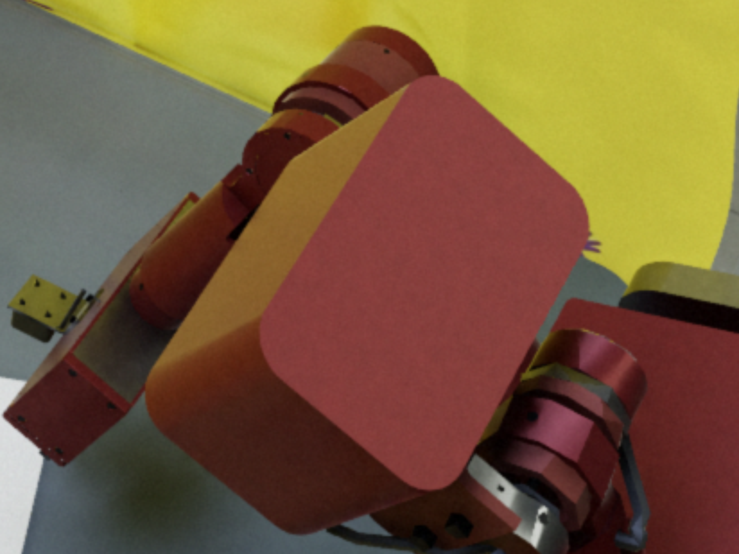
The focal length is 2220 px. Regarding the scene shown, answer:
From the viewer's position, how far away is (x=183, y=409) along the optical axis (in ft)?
1.98

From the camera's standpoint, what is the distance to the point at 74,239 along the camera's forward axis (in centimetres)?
143.6

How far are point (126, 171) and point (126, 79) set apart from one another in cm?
7.6

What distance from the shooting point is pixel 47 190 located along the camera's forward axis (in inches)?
57.21

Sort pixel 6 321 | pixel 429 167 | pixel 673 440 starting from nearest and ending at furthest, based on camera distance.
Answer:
pixel 429 167 < pixel 673 440 < pixel 6 321

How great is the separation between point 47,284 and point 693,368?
0.50m

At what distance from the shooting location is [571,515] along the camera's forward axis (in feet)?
2.06

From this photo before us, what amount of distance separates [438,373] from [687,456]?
20.8 centimetres

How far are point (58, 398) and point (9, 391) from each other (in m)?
0.25

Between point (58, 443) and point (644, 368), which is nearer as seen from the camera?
point (644, 368)

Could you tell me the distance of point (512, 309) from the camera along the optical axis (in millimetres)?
607

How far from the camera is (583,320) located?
0.82 metres

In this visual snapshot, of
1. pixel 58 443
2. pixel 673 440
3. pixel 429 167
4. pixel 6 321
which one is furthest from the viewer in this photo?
pixel 6 321

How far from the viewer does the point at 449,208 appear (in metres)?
0.60

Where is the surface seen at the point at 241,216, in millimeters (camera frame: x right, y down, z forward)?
(-62, -29, 1069)

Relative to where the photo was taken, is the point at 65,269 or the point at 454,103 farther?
the point at 65,269

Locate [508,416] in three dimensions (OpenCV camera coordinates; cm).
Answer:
(3.9, 3.9, 63.1)

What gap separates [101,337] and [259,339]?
1.864 feet

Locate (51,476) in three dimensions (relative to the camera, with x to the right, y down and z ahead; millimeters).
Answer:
(-193, 120, 1345)

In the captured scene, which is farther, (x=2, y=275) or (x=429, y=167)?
(x=2, y=275)

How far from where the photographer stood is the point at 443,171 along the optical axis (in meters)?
0.61

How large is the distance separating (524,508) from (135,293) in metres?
0.55

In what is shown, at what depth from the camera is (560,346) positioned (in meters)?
0.65
